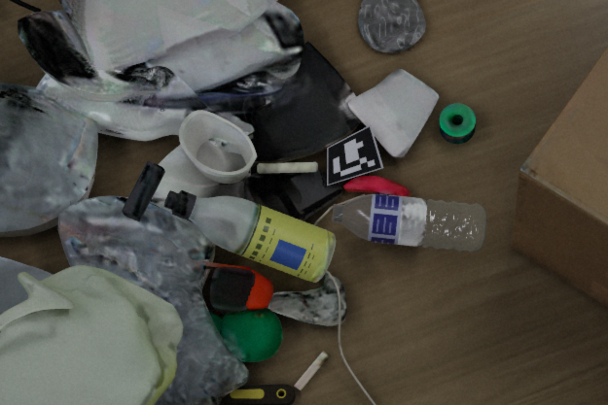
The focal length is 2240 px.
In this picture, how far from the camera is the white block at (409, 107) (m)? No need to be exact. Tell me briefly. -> 2.7 m or so.
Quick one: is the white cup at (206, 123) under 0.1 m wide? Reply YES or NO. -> YES
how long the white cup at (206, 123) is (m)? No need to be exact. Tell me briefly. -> About 0.1 m, I think.
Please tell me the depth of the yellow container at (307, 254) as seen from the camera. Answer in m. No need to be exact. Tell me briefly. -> About 2.6 m.
